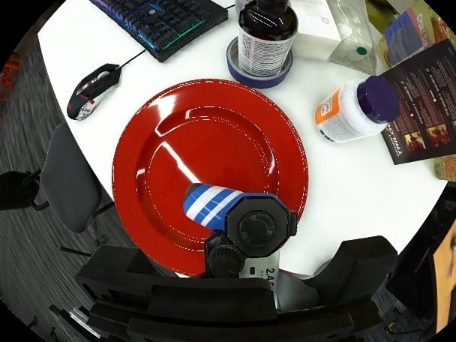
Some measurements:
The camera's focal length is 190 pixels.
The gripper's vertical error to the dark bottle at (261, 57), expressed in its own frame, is 0.191 m up.
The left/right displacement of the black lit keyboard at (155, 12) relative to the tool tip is 0.139 m left.
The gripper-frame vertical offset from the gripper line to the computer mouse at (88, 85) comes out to 0.203 m up.
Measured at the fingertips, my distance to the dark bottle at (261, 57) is 0.217 m.
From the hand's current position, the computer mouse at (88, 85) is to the left.
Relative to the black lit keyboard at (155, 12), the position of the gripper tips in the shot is lower.
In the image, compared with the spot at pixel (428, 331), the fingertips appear higher.
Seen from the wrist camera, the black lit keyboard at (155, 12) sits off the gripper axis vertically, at 0.326 m up.
